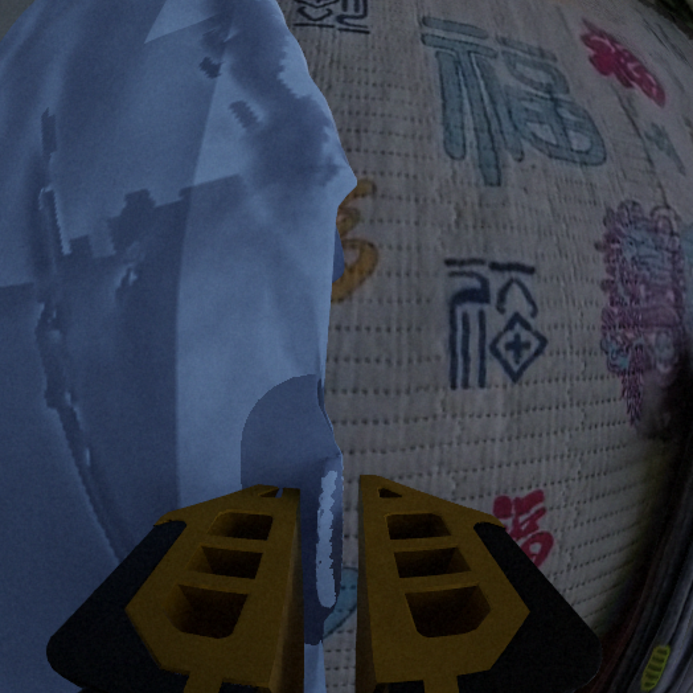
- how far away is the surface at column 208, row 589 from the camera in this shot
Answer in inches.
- 1.7 inches
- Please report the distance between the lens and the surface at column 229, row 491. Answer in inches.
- 3.2 inches
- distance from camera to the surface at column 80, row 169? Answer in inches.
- 4.2 inches
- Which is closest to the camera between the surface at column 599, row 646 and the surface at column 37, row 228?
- the surface at column 599, row 646
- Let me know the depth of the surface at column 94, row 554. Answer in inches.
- 3.4 inches
